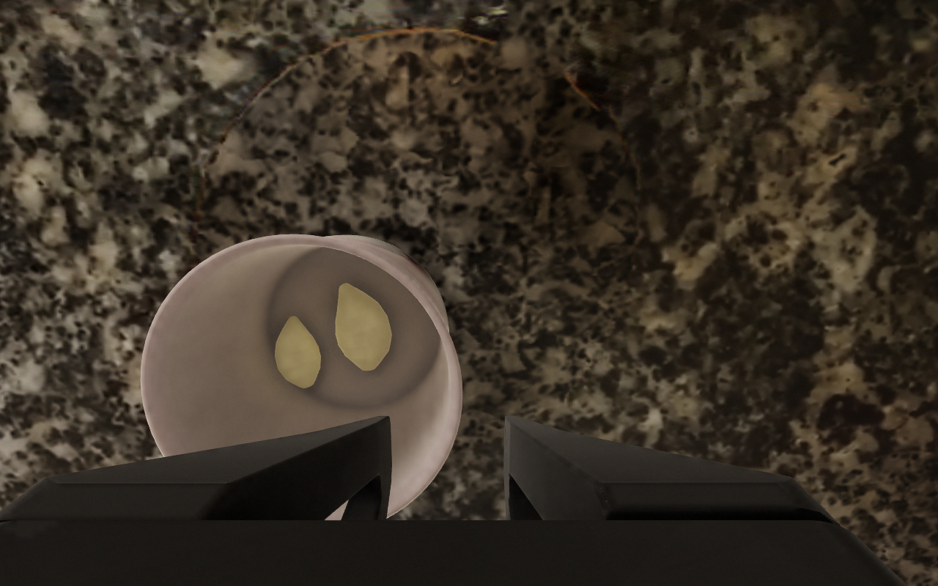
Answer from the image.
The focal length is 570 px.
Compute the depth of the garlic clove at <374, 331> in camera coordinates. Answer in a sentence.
From the lens, the garlic clove at <374, 331> is about 24.0 centimeters away.

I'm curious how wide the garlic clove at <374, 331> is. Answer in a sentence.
The garlic clove at <374, 331> is roughly 2.4 centimeters across.

